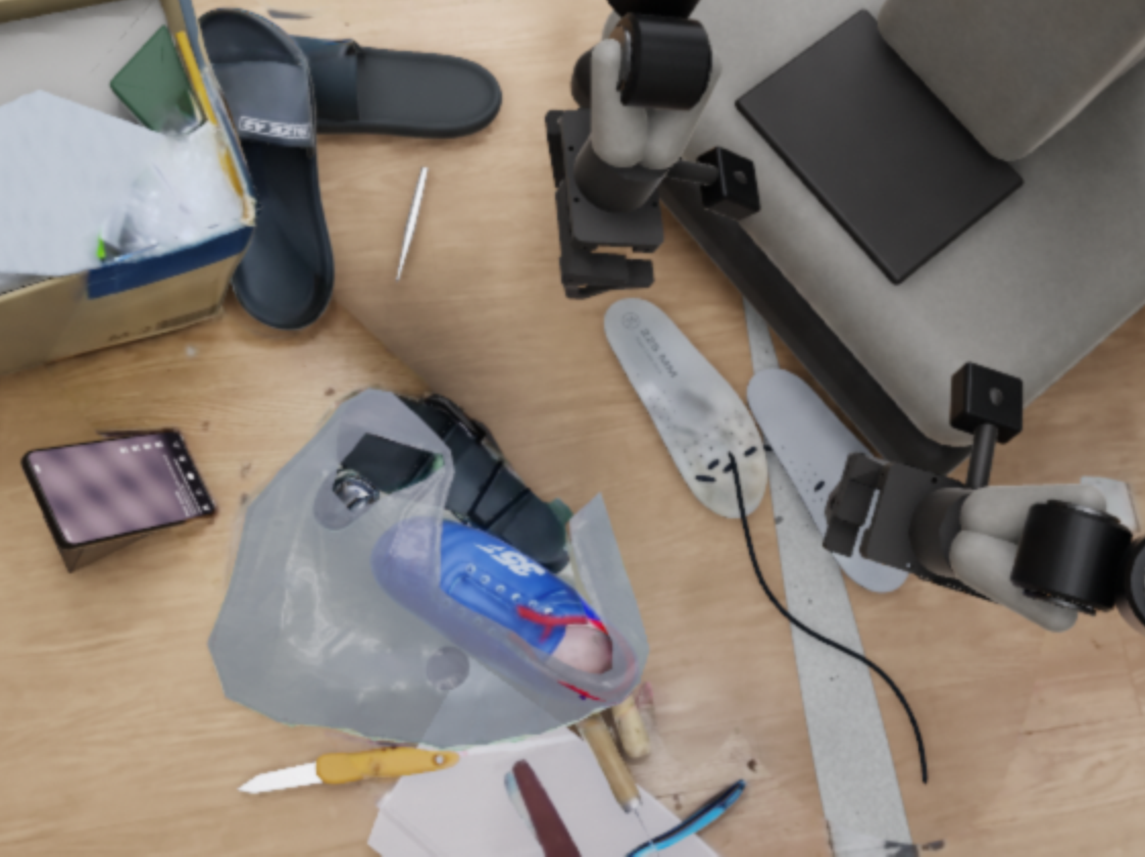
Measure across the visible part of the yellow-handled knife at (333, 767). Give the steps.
Real size ≈ 16.6 cm
Endpoints: (253, 777), (458, 754)
Apparent size = √((458 − 253)² + (777 − 754)²) = 206 px
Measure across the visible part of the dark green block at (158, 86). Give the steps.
Real size ≈ 5.6 cm
Endpoints: (120, 103), (185, 75)
Apparent size = √((185 − 120)² + (103 − 75)²) = 71 px
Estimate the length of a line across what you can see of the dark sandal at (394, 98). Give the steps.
Real size ≈ 8.3 cm
Endpoints: (393, 136), (396, 51)
Apparent size = √((396 − 393)² + (136 − 51)²) = 85 px
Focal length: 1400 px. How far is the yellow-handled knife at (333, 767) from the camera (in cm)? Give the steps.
Distance = focal length × real size ÷ apparent size = 1400 × 16.6 ÷ 206 = 112.8 cm
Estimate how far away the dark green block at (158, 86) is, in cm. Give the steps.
Distance = focal length × real size ÷ apparent size = 1400 × 5.6 ÷ 71 = 110.4 cm
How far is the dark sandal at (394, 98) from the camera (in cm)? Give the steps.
Distance = focal length × real size ÷ apparent size = 1400 × 8.3 ÷ 85 = 136.7 cm
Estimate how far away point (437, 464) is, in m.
1.22
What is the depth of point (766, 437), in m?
1.26
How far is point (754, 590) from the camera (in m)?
1.22
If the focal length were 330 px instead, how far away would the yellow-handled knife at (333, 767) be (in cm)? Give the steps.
Distance = focal length × real size ÷ apparent size = 330 × 16.6 ÷ 206 = 26.6 cm
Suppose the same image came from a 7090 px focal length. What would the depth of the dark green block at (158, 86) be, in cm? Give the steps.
Distance = focal length × real size ÷ apparent size = 7090 × 5.6 ÷ 71 = 559.2 cm
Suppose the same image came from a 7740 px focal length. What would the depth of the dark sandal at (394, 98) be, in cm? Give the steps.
Distance = focal length × real size ÷ apparent size = 7740 × 8.3 ÷ 85 = 755.8 cm
